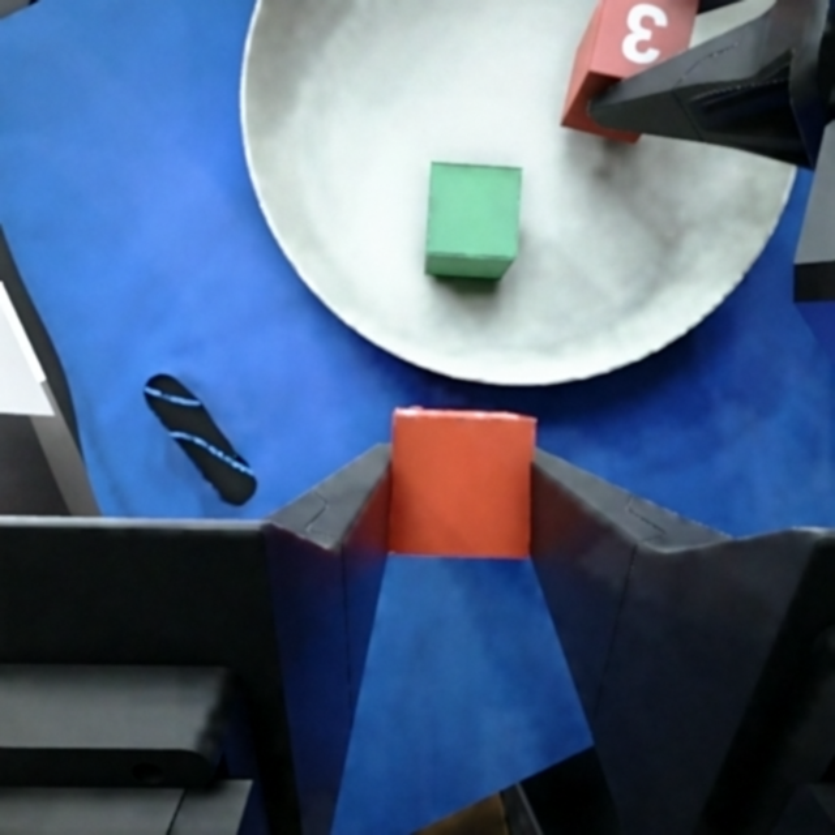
please estimate depth for the red cube near [441, 459]
Report lengths in mm.
About 94 mm from the camera.
please estimate depth for the green cube near [475, 230]
Report lengths in mm.
About 155 mm from the camera.
Exceeds 15 mm in width: the red cube near [441, 459]? Yes or no?
yes
How wide is the green cube near [475, 230] where the fingers would close on it, in mm?
That'd be about 32 mm.
